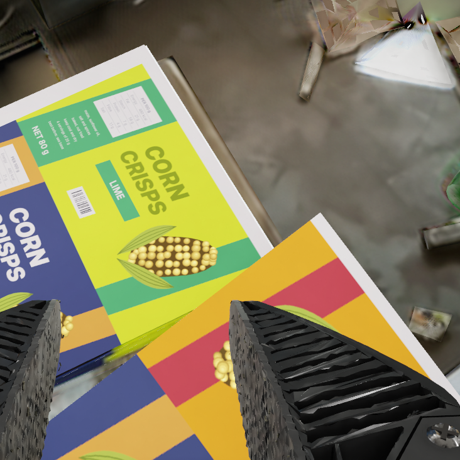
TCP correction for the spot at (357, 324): right by 14.5 cm, then down by 19.5 cm
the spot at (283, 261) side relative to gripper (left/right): right
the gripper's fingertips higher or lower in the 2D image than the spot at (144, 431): higher
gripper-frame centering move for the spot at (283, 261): right by 9.5 cm, then down by 15.6 cm
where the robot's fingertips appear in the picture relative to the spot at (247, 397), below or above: above
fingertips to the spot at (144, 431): 34.0 cm
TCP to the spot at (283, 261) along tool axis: 32.6 cm
